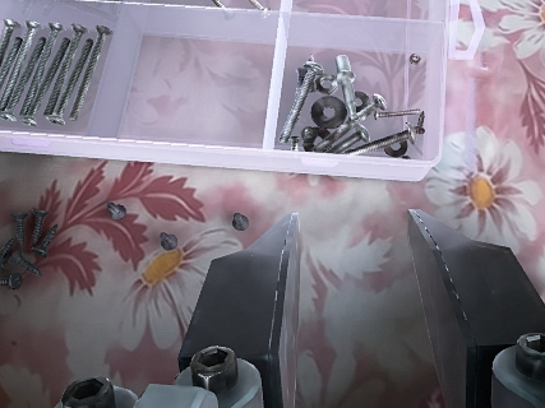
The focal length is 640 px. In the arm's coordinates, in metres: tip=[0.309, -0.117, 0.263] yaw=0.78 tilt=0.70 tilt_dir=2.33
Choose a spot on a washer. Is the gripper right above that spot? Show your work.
Washer: pixel (322, 121)
Going straight down, the gripper lands at: (342, 326)
Error right in the image ~ -0.006 m
Error up in the image ~ 0.102 m
Image right, in the arm's axes = (cos(yaw), sin(yaw)) = (cos(0.78), sin(0.78)) = (0.711, 0.703)
Image up, in the arm's axes = (-sin(yaw), cos(yaw)) = (-0.703, 0.711)
Move = error right * image right + error up * image up = -0.006 * (0.711, 0.703) + 0.102 * (-0.703, 0.711) = (-0.076, 0.068) m
Goal = tip + move = (0.309, -0.117) + (-0.076, 0.068) = (0.233, -0.049) m
Distance to move = sqrt((-0.076)**2 + 0.068**2) = 0.102 m
Lined up (within 0.02 m)? 0.102 >= 0.02, so no
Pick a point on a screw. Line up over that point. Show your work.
Screw: pixel (283, 138)
Going straight down, the gripper lands at: (342, 326)
Error right in the image ~ -0.025 m
Error up in the image ~ 0.091 m
Image right, in the arm's axes = (cos(yaw), sin(yaw)) = (cos(0.78), sin(0.78)) = (0.711, 0.703)
Image up, in the arm's axes = (-sin(yaw), cos(yaw)) = (-0.703, 0.711)
Move = error right * image right + error up * image up = -0.025 * (0.711, 0.703) + 0.091 * (-0.703, 0.711) = (-0.082, 0.047) m
Goal = tip + move = (0.309, -0.117) + (-0.082, 0.047) = (0.227, -0.070) m
Distance to move = sqrt((-0.082)**2 + 0.047**2) = 0.095 m
Lined up to begin with (within 0.02 m)? 0.095 >= 0.02, so no
